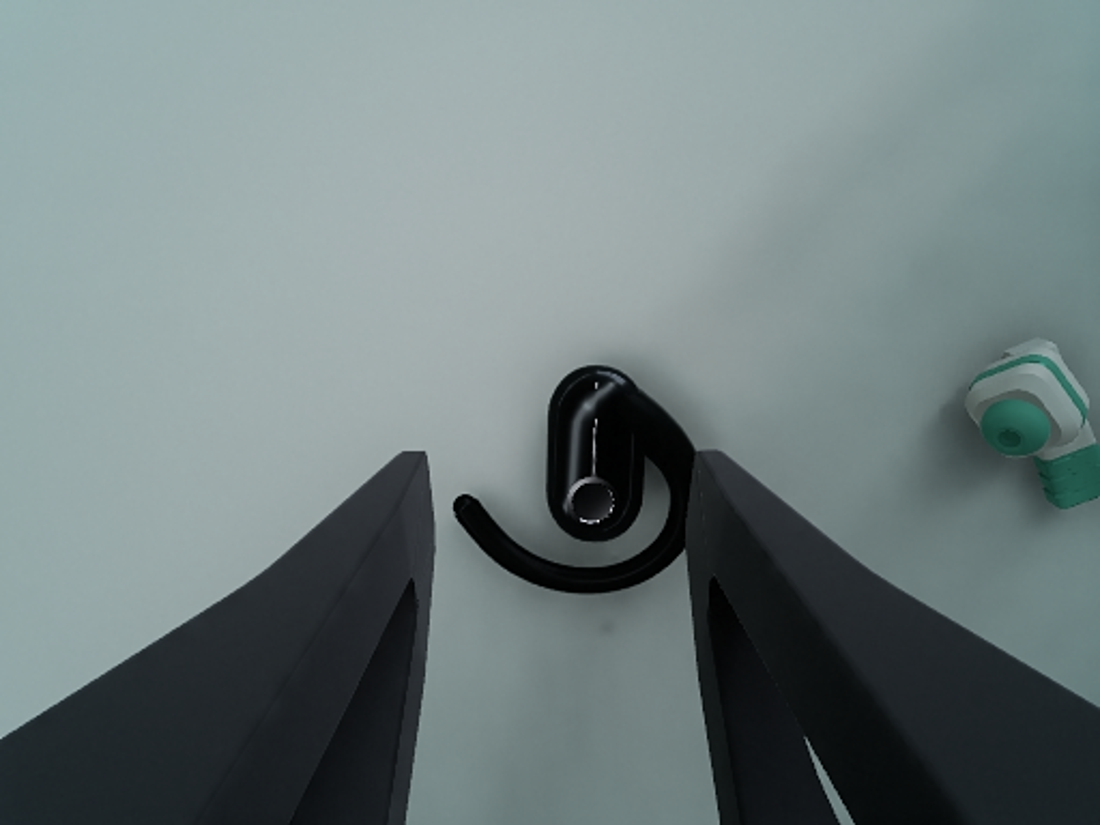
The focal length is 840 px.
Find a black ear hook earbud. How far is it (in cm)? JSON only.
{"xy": [598, 501], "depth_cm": 14.0}
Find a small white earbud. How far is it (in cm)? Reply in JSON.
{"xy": [1023, 396], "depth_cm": 12.2}
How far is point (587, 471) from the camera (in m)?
0.14
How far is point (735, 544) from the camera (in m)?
0.08
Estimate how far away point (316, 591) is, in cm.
6.0
